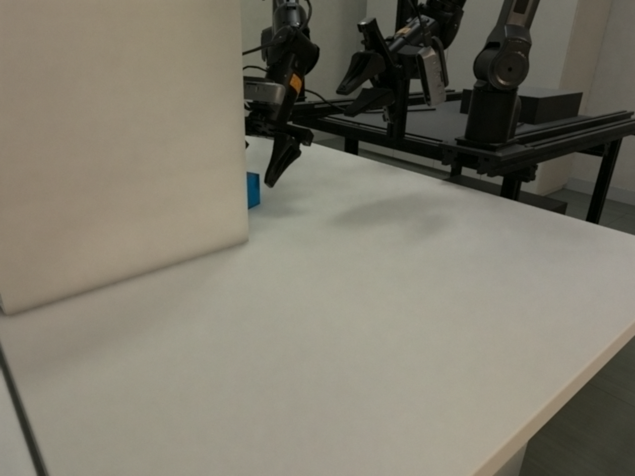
Input: how far away is pixel [322, 422] from the camera in this shot
Output: Approximately 0.321 m.
Input: Do you think pixel [18, 55] or pixel [425, 445] is closer to the camera?
Output: Pixel [425, 445].
Input: Could you work out the distance between pixel [25, 213] and pixel [368, 203]?
Output: Approximately 0.467 m.
Input: Pixel [429, 301] — depth?
Output: Approximately 0.470 m.
Input: Compare pixel [158, 119] with pixel [368, 203]: which one is closer to the camera?
Output: Pixel [158, 119].
Input: Check whether the distance from the camera to pixel [25, 213] exceeds 0.7 m. (Y/N)
Output: N.
Input: Measure how far pixel [18, 55] and pixel [429, 301] are from each other.
Output: Approximately 0.418 m.
Input: Estimate the distance that separates pixel [425, 445] and pixel [158, 119].
Output: Approximately 0.375 m.
